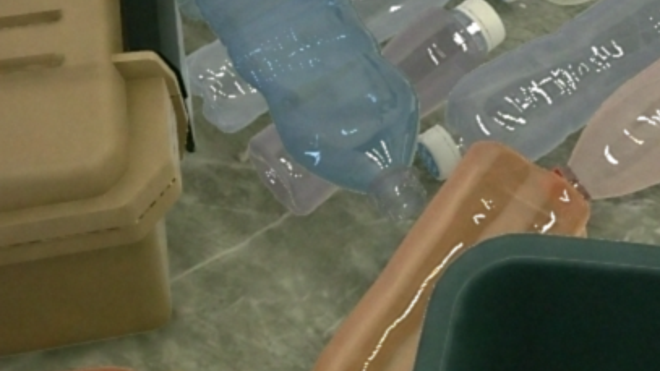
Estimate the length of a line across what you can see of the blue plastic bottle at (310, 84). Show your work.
True span: about 7.5 cm
Opposite edges: (269, 113), (376, 39)
Apparent span = sqrt((376 - 269)^2 + (113 - 39)^2) = 130 px
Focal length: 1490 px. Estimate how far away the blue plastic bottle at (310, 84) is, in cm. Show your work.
Distance = focal length * true span / apparent span = 1490 * 7.5 / 130 = 86.0 cm
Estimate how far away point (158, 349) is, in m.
0.840
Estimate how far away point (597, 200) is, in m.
0.900
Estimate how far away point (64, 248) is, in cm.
69.9
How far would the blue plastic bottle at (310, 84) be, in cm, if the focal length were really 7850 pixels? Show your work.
Distance = focal length * true span / apparent span = 7850 * 7.5 / 130 = 452.9 cm
